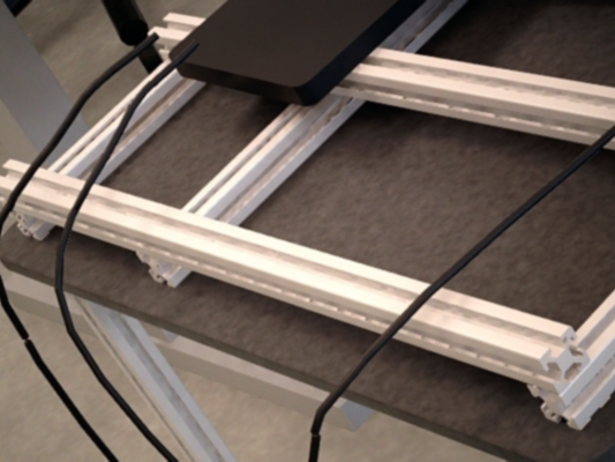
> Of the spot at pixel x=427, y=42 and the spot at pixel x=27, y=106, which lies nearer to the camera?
The spot at pixel x=427, y=42.
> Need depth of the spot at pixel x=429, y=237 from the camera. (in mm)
1051 mm.
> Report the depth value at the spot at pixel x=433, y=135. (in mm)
1120 mm.
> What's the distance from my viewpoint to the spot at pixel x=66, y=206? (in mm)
1166 mm.
